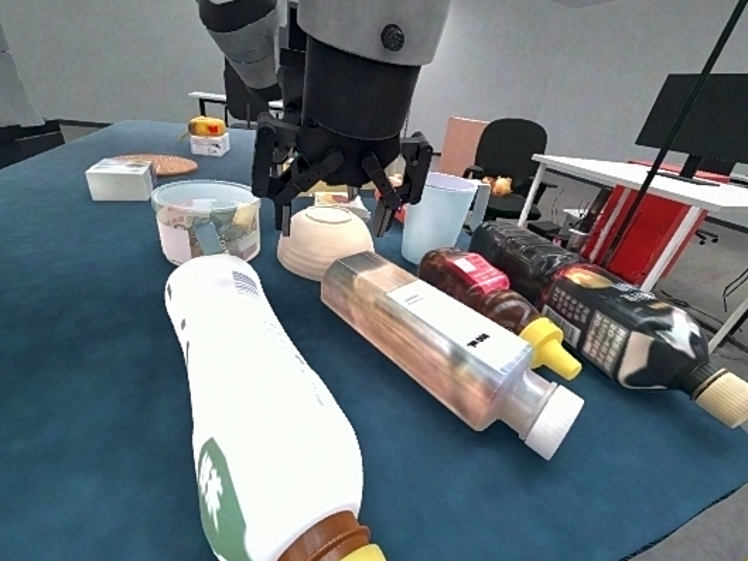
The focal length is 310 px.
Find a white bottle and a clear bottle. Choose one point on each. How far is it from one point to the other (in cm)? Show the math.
White bottle: pixel (275, 517), depth: about 10.4 cm
Clear bottle: pixel (403, 314), depth: about 22.2 cm
Gap in the image plane: about 7.3 cm
Depth gap = 22.2 - 10.4 = 11.8 cm
Total distance = sqrt(gap in the image plane^2 + depth gap^2) = sqrt(7.3^2 + 11.8^2) = 13.9 cm
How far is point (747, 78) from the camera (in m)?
1.259
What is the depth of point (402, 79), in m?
0.191
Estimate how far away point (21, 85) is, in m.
0.689
